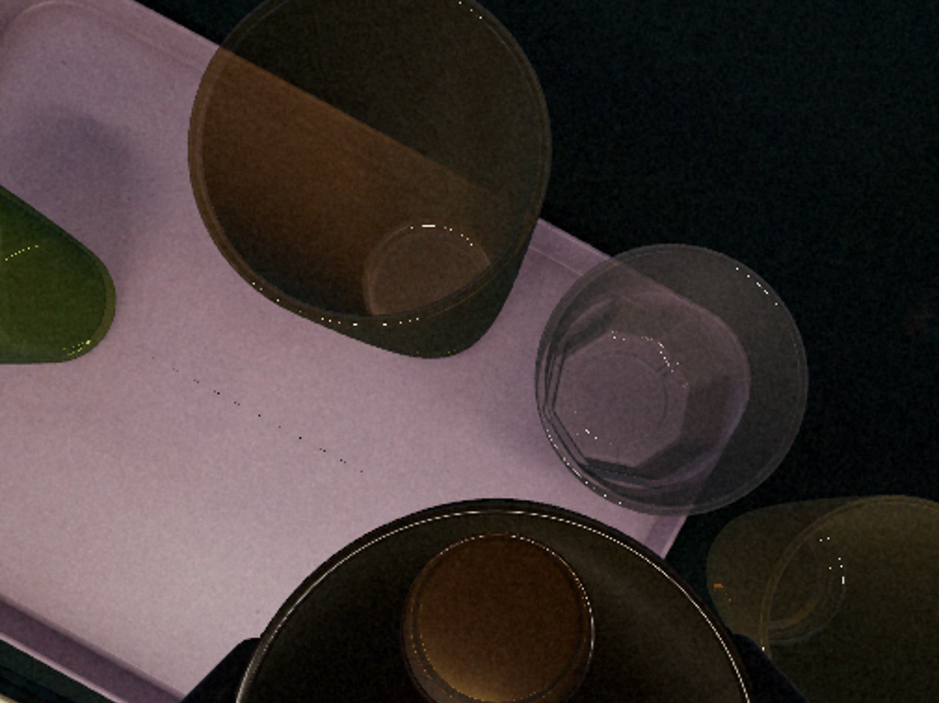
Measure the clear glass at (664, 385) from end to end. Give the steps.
Real size ≈ 8.4 cm
Edges: (574, 476), (767, 283)
Size in pixels = √((767 − 574)² + (476 − 283)²) = 273 px
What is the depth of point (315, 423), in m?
0.28
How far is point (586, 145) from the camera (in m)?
0.29
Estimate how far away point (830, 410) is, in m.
0.28
